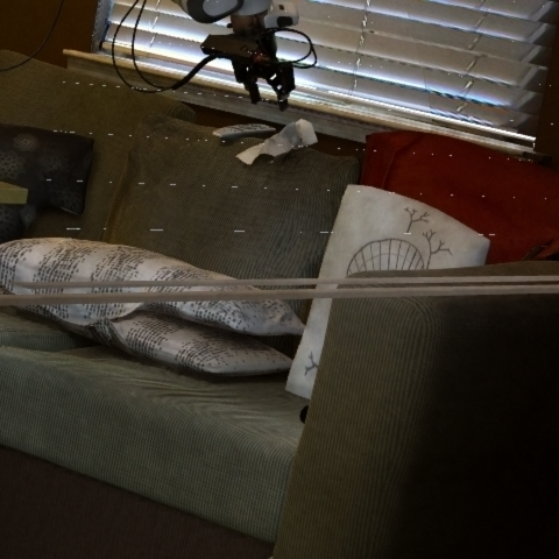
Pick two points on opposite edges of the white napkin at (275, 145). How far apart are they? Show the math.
Real span ~ 16.0 cm
Opposite edges: (242, 161), (313, 128)
Apparent span = sqrt((313 - 242)**2 + (161 - 128)**2) = 78 px
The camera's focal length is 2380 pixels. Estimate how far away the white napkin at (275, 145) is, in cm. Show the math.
Distance = focal length * real span / apparent span = 2380 * 16.0 / 78 = 488.2 cm
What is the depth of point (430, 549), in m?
3.792
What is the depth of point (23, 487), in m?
4.119
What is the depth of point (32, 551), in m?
4.109
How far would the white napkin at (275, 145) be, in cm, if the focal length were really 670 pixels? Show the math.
Distance = focal length * real span / apparent span = 670 * 16.0 / 78 = 137.4 cm
